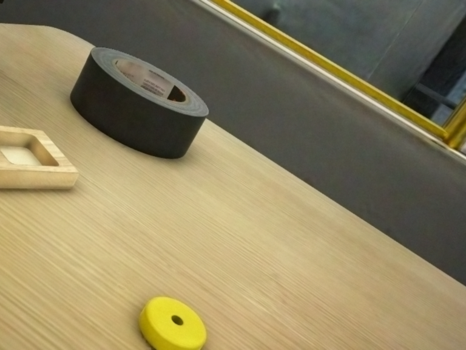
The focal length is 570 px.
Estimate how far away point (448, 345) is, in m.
0.483
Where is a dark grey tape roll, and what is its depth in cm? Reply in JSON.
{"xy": [124, 109], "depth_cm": 49.4}
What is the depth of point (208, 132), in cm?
67.1
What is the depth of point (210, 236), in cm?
43.7
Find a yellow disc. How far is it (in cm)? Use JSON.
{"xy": [161, 325], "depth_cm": 29.3}
